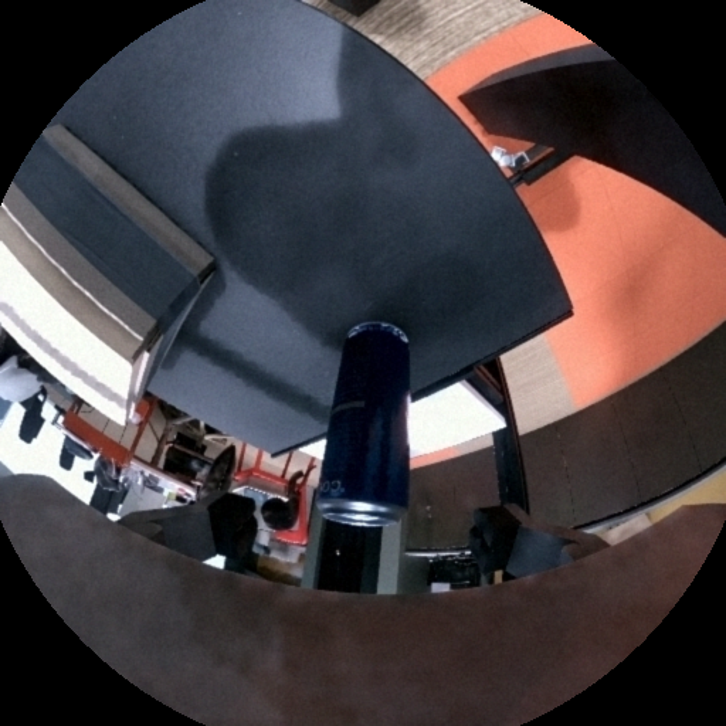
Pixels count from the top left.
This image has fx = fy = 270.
Farther one, the spot at pixel (236, 280) or the spot at pixel (312, 142)?
the spot at pixel (236, 280)

Find the distance between the blue can at (372, 455) and the camera.
13.3 centimeters

Please tell me the depth of the spot at pixel (491, 426) as seen from the camera.
31.8 centimeters

Distance between the blue can at (372, 455) and the spot at pixel (570, 522) please
188.4 centimeters

is the camera less than 40 centimeters away from the spot at pixel (238, 363)
Write 1 for yes and 0 for no.
1

Find the depth of the spot at pixel (336, 506).
12.1 centimeters

Distance from the spot at pixel (224, 319) to the spot at pixel (491, 426)?
32.6 centimeters

Compute the depth difference, the spot at pixel (570, 522) minus the spot at pixel (224, 319).
92.4 centimeters

